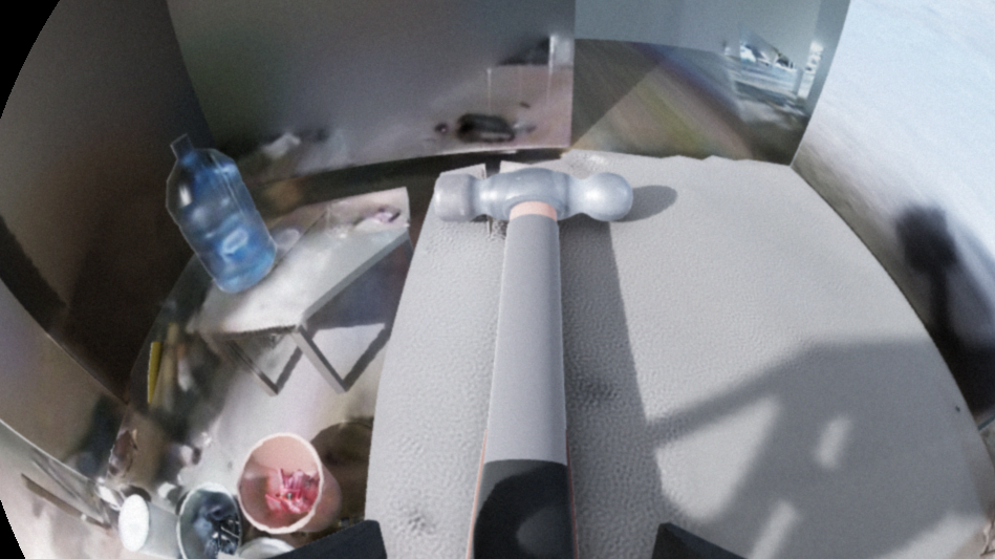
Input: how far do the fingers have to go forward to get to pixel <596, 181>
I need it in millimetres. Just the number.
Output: 132
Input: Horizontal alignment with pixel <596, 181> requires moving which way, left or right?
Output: right
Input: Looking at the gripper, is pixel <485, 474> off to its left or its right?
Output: left
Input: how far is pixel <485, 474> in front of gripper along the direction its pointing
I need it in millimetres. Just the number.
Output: 28
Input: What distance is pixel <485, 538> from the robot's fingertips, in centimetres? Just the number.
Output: 1.6
